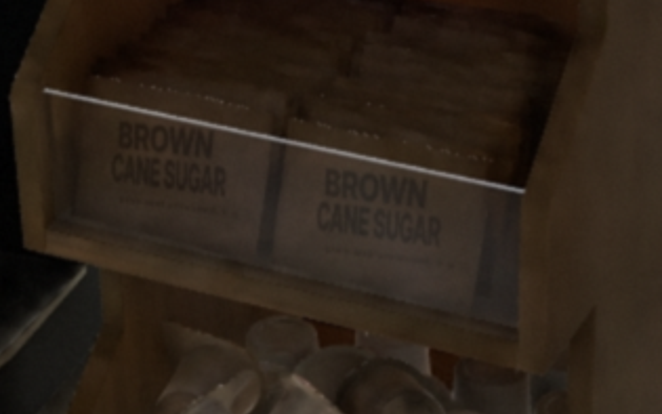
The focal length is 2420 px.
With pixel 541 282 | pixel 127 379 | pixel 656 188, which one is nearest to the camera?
pixel 541 282

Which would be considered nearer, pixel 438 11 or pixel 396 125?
pixel 396 125

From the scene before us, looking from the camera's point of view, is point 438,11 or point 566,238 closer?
point 566,238

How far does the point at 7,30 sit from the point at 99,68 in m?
0.143

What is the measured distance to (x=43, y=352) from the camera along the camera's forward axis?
87.7cm

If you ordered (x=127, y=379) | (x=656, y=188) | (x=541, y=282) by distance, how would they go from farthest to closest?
1. (x=127, y=379)
2. (x=656, y=188)
3. (x=541, y=282)

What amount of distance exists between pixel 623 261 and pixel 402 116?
3.20 inches

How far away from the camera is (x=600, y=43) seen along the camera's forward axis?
2.153 feet

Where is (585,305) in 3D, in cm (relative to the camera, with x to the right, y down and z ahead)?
(7.2, 2.8, 69.0)

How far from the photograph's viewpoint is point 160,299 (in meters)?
0.807

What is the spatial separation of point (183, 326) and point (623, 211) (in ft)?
0.570

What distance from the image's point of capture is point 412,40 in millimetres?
738

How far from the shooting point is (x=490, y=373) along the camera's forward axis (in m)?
0.835

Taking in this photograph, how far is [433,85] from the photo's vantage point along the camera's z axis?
2.327ft

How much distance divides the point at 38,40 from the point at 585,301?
0.177 metres

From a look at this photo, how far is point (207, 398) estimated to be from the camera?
0.770m

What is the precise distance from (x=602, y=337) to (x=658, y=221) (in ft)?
0.168

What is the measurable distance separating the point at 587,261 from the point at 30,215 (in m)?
0.168

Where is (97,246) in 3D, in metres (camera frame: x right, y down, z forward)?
(-0.069, 0.012, 0.719)

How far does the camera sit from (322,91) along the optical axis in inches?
28.40

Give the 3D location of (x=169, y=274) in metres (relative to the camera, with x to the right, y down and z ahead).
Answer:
(-0.048, 0.020, 0.711)

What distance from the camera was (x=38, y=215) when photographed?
723 mm
